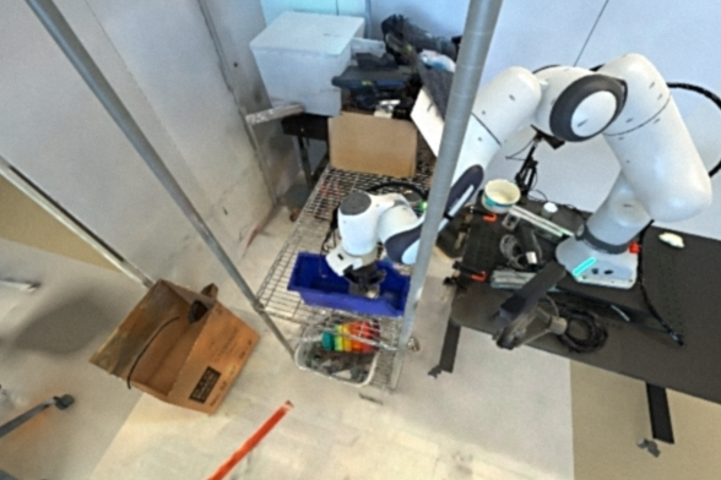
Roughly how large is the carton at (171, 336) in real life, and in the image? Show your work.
Physical size ≈ 56.5 cm
Edge pixels: (132, 310), (235, 378)
Size in the image = sqrt((235 - 132)^2 + (378 - 310)^2) = 123 px
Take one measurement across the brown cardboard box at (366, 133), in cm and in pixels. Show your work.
Physical size ≈ 38.0 cm
Edge pixels: (328, 127), (419, 142)
Size in the image = sqrt((419 - 328)^2 + (142 - 127)^2) = 92 px
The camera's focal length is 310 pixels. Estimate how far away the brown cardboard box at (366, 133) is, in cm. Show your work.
Distance from the camera = focal length * physical size / size in the image = 310 * 38.0 / 92 = 128.0 cm
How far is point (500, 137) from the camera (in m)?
0.578
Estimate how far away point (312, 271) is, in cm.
103.1
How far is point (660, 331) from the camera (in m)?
0.900
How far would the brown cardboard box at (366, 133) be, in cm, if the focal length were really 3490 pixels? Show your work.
Distance from the camera = focal length * physical size / size in the image = 3490 * 38.0 / 92 = 1441.5 cm
